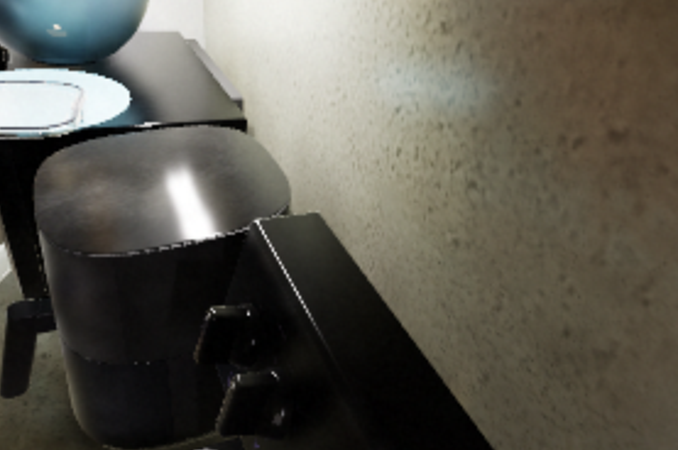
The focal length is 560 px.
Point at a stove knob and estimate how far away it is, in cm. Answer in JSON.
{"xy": [260, 402], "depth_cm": 38.2}
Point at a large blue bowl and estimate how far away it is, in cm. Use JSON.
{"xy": [57, 20], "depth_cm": 79.6}
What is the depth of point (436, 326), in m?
0.497
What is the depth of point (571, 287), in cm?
34.4
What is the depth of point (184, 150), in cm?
65.8
